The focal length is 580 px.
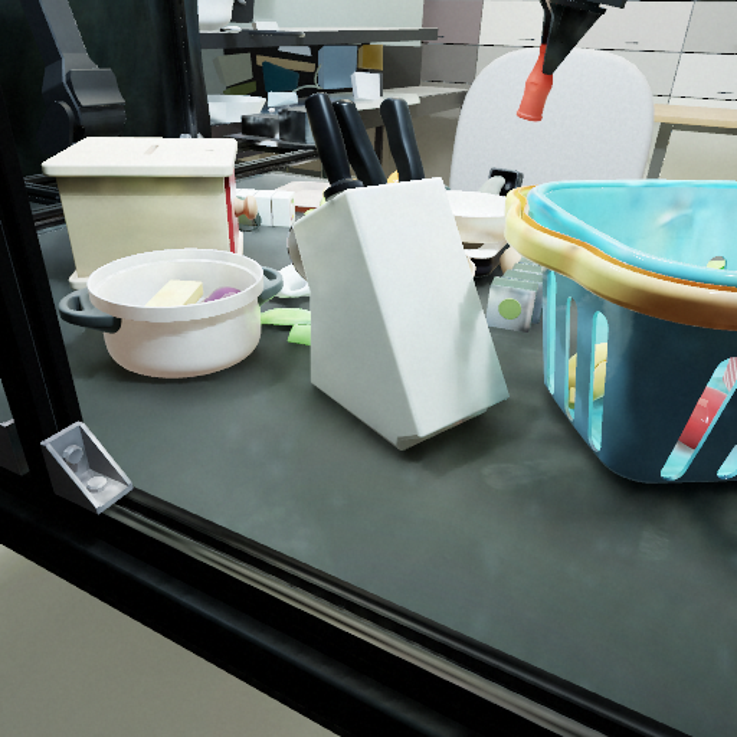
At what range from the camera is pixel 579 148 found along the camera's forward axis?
4.424 feet

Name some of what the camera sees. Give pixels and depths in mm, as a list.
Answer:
- round container (163, 338): 370 mm
- black knife handle (402, 138): 341 mm
- teal basket (668, 290): 222 mm
- toy knife block (409, 252): 320 mm
- red container (534, 98): 644 mm

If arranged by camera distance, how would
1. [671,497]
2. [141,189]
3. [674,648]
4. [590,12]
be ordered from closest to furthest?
1. [674,648]
2. [671,497]
3. [141,189]
4. [590,12]

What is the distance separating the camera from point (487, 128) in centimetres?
142.8

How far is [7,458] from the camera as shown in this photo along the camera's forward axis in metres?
0.270

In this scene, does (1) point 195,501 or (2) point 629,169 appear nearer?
(1) point 195,501

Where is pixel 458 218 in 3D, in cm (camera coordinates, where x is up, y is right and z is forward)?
(13.9, 8.3, 53.8)

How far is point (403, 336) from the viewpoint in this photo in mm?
311

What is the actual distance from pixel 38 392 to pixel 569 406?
288 mm

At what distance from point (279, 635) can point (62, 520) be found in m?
0.125

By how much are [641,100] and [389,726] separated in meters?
1.408

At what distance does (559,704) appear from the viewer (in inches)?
7.58

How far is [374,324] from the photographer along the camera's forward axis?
314 millimetres

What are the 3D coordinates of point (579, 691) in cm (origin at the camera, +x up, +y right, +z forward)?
(-10.6, 6.9, 19.1)

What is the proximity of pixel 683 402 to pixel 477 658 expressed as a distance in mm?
153

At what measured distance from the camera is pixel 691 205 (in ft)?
1.255

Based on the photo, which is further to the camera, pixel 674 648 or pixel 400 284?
pixel 400 284

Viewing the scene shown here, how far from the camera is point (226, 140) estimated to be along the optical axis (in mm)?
604
